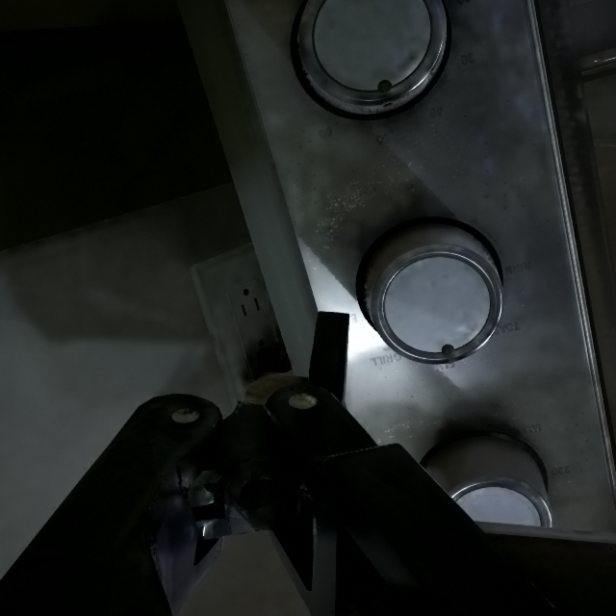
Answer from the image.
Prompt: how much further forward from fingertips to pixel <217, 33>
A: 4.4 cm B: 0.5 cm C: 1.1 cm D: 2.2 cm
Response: A: 4.4 cm

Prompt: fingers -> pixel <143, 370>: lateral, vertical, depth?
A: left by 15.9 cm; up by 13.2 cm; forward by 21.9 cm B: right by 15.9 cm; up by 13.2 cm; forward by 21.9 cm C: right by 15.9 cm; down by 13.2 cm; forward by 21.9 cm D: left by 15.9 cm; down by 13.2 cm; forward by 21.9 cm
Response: D: left by 15.9 cm; down by 13.2 cm; forward by 21.9 cm

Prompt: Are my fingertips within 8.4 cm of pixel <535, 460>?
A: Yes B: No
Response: A: Yes

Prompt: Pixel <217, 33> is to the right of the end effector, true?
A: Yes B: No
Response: B: No

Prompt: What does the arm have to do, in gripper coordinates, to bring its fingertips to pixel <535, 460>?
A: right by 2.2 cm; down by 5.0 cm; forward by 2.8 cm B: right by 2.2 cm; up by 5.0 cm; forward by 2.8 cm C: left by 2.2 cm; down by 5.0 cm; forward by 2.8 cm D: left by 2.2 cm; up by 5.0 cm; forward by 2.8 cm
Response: A: right by 2.2 cm; down by 5.0 cm; forward by 2.8 cm

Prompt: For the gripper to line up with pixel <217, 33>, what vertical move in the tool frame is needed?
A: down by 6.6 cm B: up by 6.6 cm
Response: B: up by 6.6 cm

